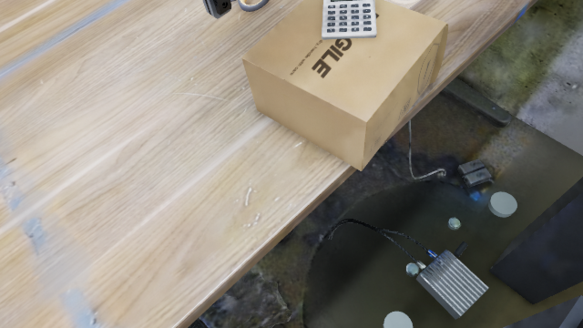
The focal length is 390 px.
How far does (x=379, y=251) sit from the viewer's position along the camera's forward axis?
1.24 m

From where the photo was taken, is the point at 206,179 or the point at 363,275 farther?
the point at 363,275

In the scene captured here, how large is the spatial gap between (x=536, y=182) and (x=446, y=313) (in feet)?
1.82

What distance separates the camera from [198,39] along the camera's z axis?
21.70 inches

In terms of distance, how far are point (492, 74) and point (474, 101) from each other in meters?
0.12

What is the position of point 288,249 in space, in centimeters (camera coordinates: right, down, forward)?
(-1.0, 27.9, 127.8)

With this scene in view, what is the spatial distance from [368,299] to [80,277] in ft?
3.11

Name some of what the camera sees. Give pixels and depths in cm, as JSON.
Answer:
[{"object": "scissors", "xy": [244, 5], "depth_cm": 56.6}, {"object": "dark grey adapter", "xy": [472, 179], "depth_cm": 130.4}, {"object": "brown cardboard box", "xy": [291, 58], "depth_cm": 38.9}]

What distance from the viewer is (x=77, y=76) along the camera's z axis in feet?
1.77

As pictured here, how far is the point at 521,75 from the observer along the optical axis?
4.321 ft

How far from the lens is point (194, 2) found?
0.60 m

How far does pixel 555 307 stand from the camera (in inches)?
14.65

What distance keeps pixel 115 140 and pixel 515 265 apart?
1.05 m

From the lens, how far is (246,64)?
1.322 feet

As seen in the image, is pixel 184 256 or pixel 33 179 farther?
pixel 33 179

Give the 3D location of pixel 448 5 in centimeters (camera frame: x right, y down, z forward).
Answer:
(21.5, -21.6, 53.4)

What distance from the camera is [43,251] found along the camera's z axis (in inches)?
16.04

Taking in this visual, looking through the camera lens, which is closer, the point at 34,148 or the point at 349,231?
the point at 34,148
